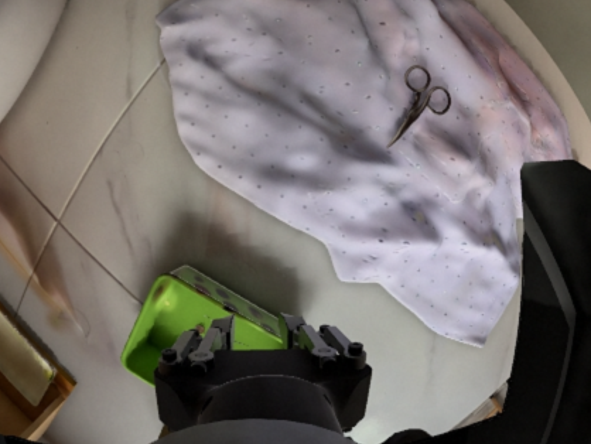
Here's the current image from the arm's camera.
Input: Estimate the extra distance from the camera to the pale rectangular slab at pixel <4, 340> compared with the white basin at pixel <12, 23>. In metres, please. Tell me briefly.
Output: Something like 0.124m.
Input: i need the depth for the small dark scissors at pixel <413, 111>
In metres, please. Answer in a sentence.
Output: The small dark scissors at pixel <413, 111> sit about 0.244m away.
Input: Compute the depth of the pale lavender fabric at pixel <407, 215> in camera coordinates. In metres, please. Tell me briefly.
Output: 0.260m or so.
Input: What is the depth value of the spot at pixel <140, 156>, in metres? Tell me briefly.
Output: Depth: 0.281m.
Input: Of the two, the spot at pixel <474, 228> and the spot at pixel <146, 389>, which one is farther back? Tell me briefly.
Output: The spot at pixel <146, 389>, I'd say.
